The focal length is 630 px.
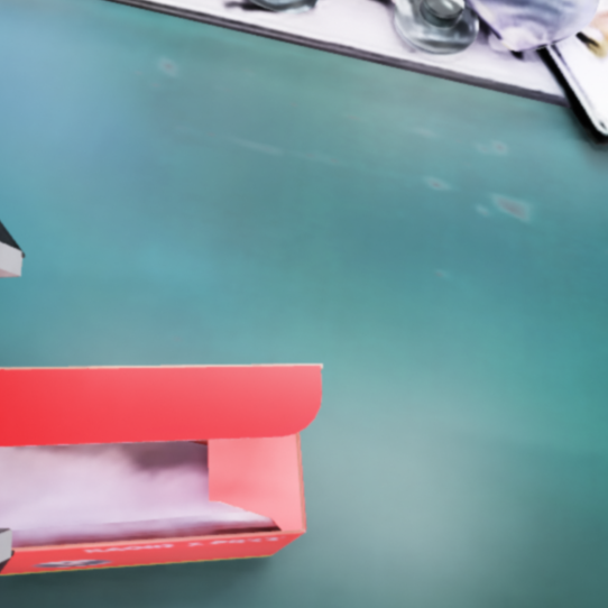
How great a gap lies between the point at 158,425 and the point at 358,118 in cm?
26.7

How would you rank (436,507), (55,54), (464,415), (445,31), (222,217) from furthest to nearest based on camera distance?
1. (445,31)
2. (55,54)
3. (222,217)
4. (464,415)
5. (436,507)

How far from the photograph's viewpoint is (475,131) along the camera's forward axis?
38.0 cm

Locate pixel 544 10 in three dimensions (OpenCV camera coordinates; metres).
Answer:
(0.147, -0.179, 0.388)

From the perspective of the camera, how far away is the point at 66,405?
147 millimetres

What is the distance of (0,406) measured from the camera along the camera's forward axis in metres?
0.14

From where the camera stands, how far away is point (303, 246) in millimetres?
324

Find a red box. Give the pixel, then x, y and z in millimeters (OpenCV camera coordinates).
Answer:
(270,418), at (-8, 28, 154)

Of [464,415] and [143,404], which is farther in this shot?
[464,415]

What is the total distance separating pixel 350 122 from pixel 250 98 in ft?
0.19

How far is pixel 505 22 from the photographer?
0.39 metres

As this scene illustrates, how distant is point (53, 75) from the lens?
13.59 inches

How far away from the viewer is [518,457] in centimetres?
29.2

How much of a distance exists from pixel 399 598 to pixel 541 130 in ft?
0.94

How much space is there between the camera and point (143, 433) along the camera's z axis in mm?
148

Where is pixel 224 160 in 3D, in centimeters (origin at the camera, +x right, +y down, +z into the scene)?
(-4.2, -7.6, 33.9)

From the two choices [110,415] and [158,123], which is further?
[158,123]

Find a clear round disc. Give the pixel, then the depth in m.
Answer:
(424, 29), 0.385 m

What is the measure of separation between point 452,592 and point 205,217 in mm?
210
